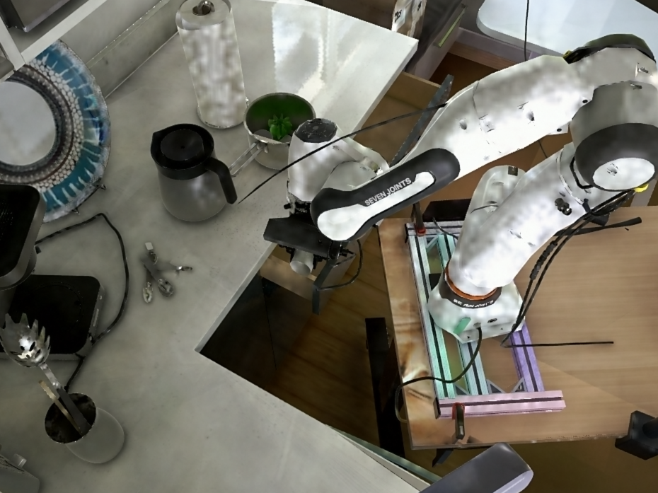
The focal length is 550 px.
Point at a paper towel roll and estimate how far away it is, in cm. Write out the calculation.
Pixel: (212, 92)
Opposite edges: (188, 64), (239, 55)
Apparent size = √((239 - 188)² + (64 - 55)²) = 52 px
Actual size ≈ 12.3 cm
Distance from the camera = focal length × actual size / apparent size = 550 × 12.3 / 52 = 130.1 cm
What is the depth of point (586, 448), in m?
1.897
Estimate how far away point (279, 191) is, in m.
1.310
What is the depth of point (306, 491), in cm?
96.5
